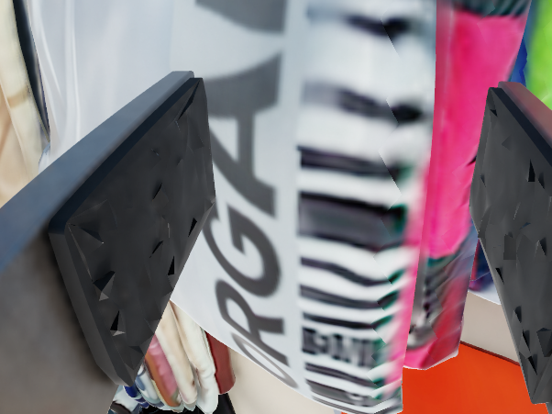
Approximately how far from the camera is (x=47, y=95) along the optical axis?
0.21 metres

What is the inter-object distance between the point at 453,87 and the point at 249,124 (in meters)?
0.05

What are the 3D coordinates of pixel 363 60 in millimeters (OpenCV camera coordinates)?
(15, -26, 78)

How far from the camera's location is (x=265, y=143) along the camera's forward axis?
9.4cm

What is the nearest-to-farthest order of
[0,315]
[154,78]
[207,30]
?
[0,315]
[207,30]
[154,78]

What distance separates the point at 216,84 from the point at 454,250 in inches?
3.52

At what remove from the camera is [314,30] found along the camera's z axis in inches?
3.13

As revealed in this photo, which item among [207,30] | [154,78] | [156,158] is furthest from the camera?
[154,78]

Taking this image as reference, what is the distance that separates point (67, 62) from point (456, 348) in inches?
7.64

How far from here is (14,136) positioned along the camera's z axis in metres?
0.27

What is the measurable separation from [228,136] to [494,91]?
5.7cm

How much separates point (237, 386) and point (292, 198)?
1.649 feet

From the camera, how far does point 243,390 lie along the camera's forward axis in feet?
1.76

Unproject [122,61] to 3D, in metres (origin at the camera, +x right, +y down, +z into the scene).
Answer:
(-0.049, -0.043, 0.134)

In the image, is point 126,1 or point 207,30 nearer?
point 207,30

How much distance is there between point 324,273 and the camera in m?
0.10

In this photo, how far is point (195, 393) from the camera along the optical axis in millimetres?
485

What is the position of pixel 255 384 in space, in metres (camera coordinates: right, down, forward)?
(-0.028, 0.199, 0.500)

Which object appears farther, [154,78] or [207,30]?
[154,78]

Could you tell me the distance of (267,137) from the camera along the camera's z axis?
0.09 metres

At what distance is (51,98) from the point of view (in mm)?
207

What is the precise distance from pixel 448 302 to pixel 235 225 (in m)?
0.09

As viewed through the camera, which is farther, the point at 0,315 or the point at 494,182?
the point at 494,182
